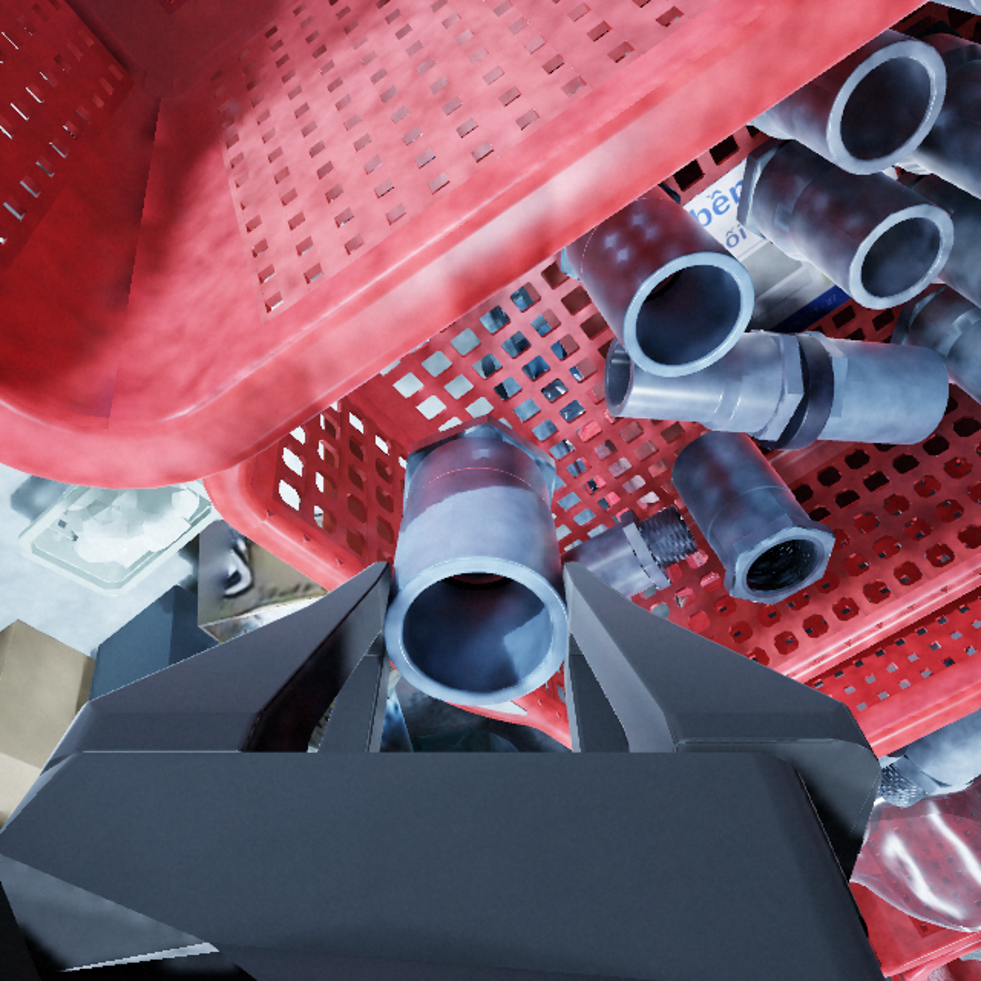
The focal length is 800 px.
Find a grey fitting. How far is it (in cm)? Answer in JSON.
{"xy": [483, 554], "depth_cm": 13.6}
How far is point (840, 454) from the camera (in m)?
0.30
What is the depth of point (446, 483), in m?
0.16
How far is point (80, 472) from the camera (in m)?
0.12
